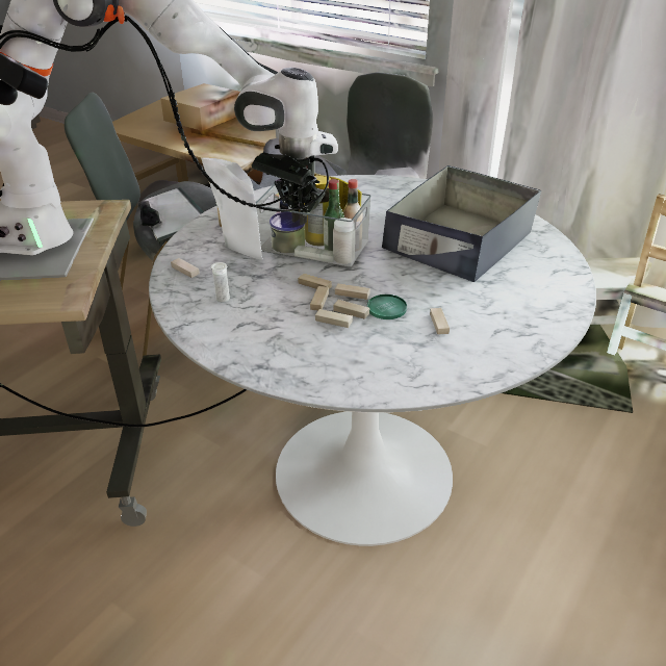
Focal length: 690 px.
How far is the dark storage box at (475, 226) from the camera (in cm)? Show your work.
Real size ~ 33.6 cm
Edges: (394, 204), (522, 240)
Size in the image = sqrt((522 - 394)**2 + (240 - 204)**2) = 133 px
Distance from the camera = focal length * real size / size in the image = 690 * 33.6 / 133 = 174.3 cm
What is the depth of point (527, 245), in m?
1.738
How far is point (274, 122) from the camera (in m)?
1.474
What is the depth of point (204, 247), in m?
1.742
